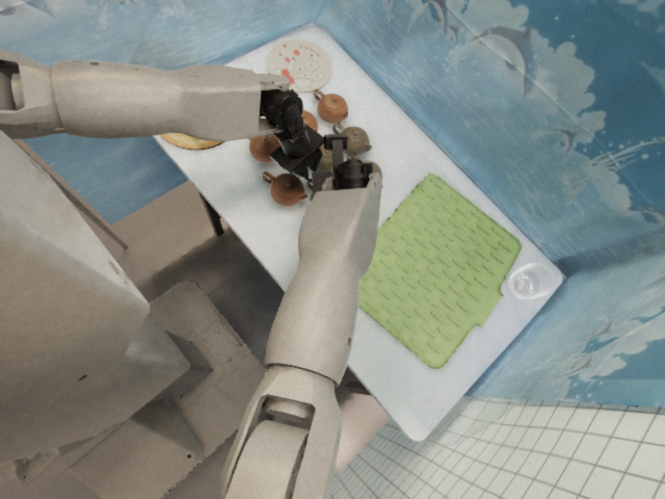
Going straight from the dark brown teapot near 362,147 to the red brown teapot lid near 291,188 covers 22 centimetres.
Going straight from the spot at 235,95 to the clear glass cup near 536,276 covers 77 centimetres.
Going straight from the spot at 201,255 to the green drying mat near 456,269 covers 107 centimetres.
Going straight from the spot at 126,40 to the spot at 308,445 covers 84 centimetres.
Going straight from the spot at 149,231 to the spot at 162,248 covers 10 centimetres.
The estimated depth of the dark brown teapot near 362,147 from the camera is 93 centimetres.
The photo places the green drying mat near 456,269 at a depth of 90 centimetres.
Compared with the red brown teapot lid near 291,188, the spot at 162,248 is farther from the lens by 70 centimetres.
